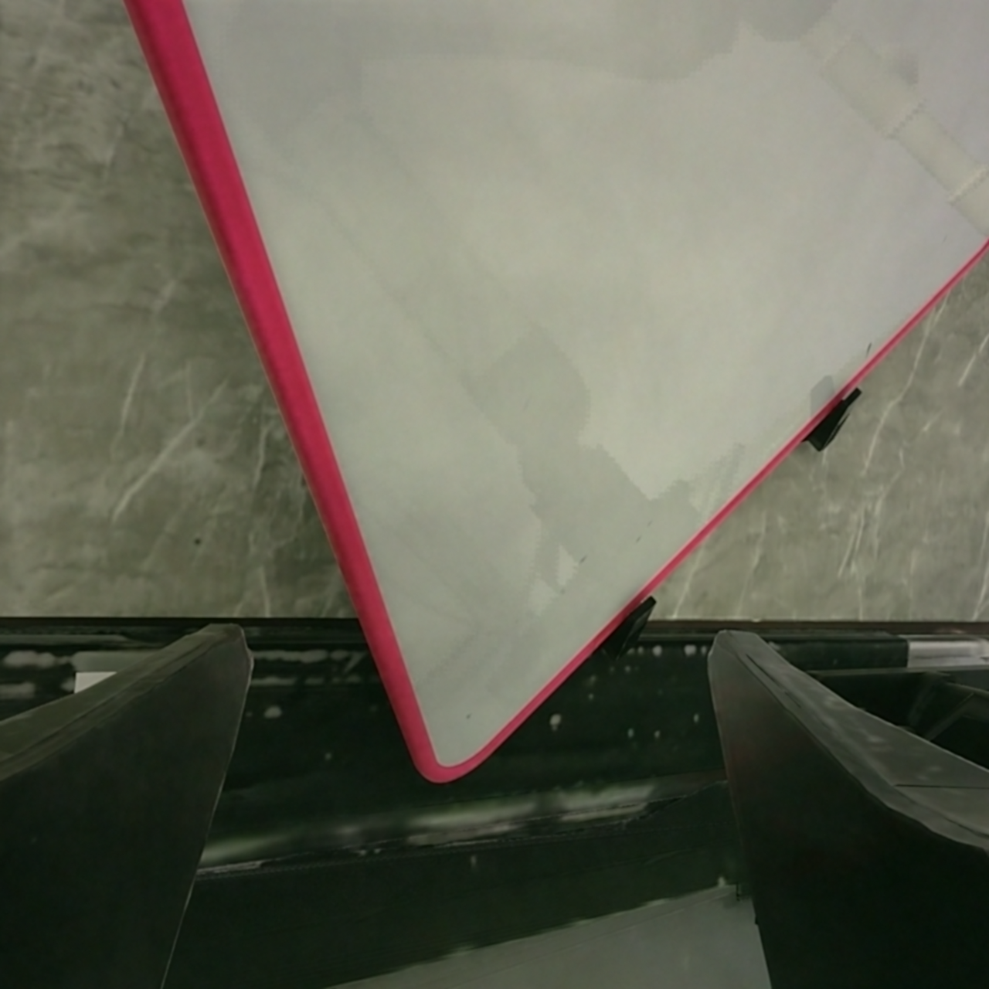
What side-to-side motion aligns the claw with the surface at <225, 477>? 3.3 inches left to line up with the surface at <225, 477>.
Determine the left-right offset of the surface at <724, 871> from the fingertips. It comes to 4.4 inches right.
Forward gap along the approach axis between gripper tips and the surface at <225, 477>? I'd say 4.1 inches.
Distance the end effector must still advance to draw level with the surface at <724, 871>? About 2.7 inches, forward only.
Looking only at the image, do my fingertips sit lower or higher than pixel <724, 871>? The fingertips are higher in the image.
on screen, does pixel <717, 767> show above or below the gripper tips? In the photo, pixel <717, 767> is below the gripper tips.
